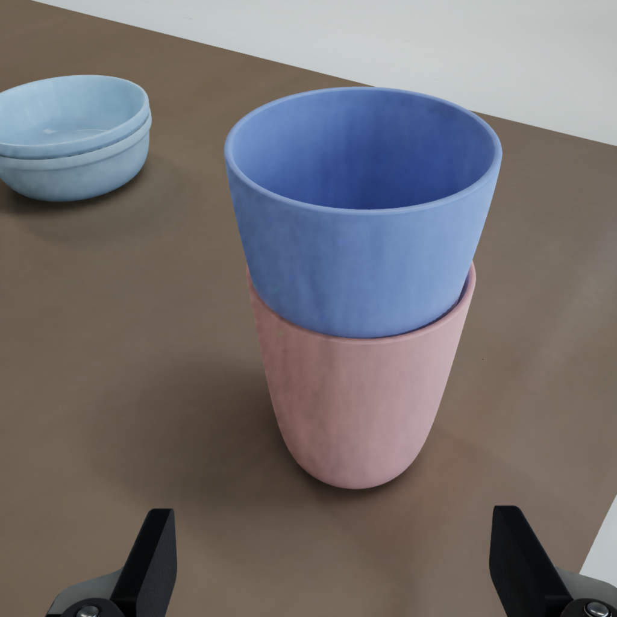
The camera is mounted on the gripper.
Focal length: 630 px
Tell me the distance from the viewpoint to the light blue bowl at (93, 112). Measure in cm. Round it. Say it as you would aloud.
fifty centimetres

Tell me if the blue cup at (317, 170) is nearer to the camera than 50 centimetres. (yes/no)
yes

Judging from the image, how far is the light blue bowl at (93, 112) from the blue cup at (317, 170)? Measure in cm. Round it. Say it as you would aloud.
thirty-three centimetres

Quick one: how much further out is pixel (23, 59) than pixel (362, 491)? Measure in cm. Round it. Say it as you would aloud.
forty centimetres

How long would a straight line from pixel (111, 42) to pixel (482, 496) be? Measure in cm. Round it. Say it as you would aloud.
sixty-five centimetres

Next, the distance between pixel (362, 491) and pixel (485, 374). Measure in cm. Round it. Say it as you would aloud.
nine centimetres

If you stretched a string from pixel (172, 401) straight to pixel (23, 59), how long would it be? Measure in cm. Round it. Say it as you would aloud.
fifty-three centimetres

